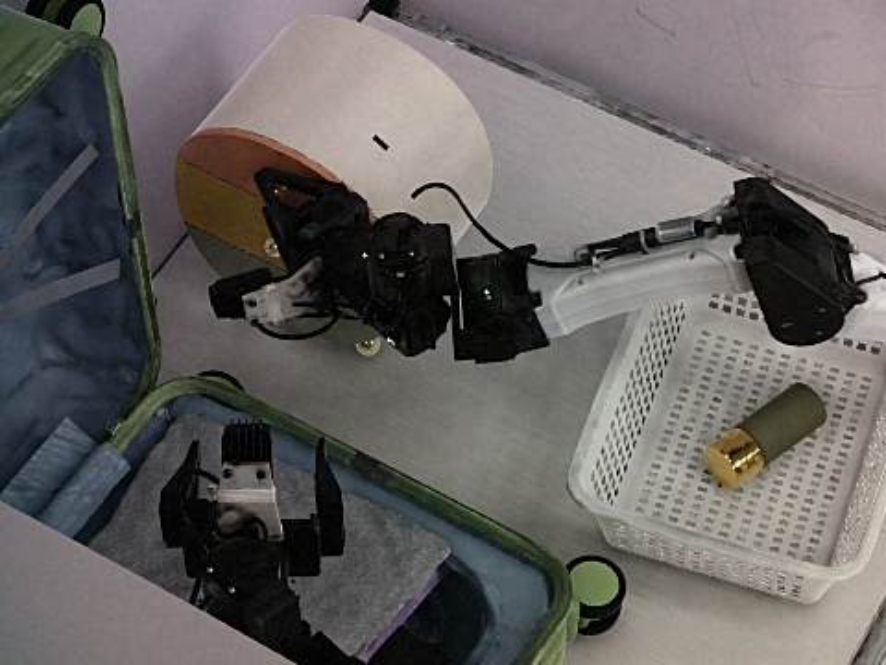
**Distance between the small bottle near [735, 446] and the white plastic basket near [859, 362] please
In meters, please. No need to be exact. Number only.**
0.2

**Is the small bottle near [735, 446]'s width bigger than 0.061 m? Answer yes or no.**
No

